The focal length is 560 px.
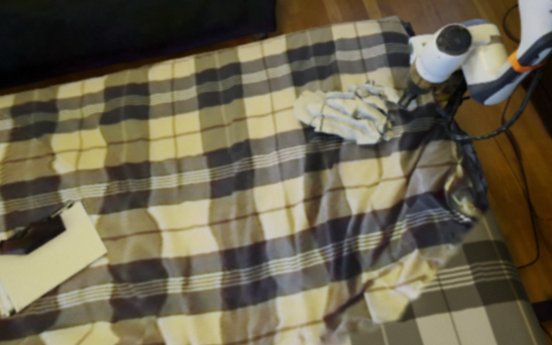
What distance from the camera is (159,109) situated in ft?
5.584

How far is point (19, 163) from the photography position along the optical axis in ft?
5.394

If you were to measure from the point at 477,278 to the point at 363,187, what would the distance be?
0.355 metres

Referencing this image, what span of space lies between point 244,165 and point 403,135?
1.446 feet

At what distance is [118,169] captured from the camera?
1.581 metres

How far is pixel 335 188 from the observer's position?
57.24 inches

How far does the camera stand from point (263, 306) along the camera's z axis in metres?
1.312

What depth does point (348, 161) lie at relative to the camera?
1.496 meters

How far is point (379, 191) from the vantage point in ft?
4.708

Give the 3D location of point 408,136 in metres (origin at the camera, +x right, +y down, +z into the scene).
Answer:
(0.360, -0.098, 1.514)

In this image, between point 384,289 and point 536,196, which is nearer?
point 384,289

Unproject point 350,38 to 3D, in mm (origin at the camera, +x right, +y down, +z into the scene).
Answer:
(237, -425, 1760)

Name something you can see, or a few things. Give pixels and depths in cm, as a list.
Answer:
- white cloth (342,109): 148.9 cm

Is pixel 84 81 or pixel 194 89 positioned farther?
pixel 84 81

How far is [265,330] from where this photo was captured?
4.197 feet

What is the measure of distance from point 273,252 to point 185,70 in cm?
71.4

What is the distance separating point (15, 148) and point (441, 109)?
4.056ft

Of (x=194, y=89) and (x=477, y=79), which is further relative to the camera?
(x=194, y=89)
